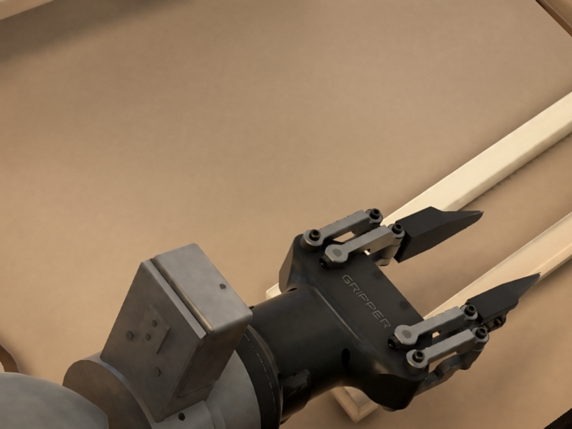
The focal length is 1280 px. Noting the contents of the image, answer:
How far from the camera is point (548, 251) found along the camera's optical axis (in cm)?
70.6

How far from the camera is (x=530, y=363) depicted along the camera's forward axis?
71.2 cm

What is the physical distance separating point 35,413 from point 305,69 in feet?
1.297

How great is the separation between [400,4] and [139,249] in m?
0.236

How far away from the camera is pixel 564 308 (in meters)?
0.726

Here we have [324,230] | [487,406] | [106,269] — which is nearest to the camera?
[324,230]

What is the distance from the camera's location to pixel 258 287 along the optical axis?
0.739m

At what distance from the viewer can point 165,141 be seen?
78.7 cm

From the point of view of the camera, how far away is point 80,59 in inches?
32.23

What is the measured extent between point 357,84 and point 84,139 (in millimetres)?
173

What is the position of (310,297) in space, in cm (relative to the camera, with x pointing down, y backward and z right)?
(3.7, -57.3, 1.1)

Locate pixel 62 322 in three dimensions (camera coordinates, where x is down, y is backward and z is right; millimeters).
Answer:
(62, -733, -128)

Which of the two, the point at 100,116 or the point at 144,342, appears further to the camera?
the point at 100,116

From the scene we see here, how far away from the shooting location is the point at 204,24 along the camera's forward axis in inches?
32.60

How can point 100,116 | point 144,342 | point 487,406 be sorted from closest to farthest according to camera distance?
point 144,342 → point 487,406 → point 100,116

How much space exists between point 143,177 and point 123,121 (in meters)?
0.043

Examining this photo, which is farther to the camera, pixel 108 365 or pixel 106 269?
pixel 106 269

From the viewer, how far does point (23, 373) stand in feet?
2.361

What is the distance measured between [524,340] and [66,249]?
0.884 feet

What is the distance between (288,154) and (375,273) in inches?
7.32

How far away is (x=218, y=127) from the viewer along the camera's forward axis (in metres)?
0.791

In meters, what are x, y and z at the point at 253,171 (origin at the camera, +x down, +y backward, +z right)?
(-0.026, -0.775, -0.019)
